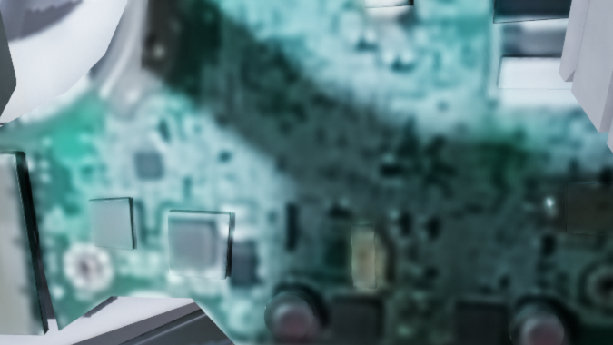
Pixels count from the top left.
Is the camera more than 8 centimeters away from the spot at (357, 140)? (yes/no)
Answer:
Yes.
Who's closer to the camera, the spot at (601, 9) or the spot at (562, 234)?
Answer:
The spot at (601, 9).
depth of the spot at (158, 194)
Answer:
11.4 centimeters.
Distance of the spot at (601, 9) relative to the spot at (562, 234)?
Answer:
4.3 centimeters.
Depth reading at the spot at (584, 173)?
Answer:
10.6 centimeters.
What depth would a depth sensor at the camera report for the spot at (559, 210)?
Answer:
10.7 centimeters.
